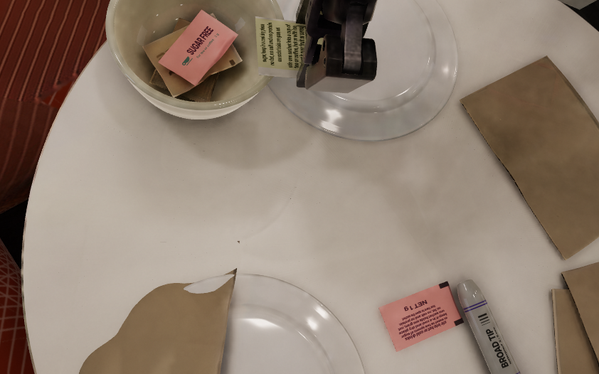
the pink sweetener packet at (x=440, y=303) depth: 19 inches.
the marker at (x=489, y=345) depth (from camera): 19 inches.
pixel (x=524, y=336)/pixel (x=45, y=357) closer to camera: Pixel (x=45, y=357).
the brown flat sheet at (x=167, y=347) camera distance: 17 inches.
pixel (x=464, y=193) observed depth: 21 inches.
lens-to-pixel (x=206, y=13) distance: 20 inches.
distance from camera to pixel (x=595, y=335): 20 inches.
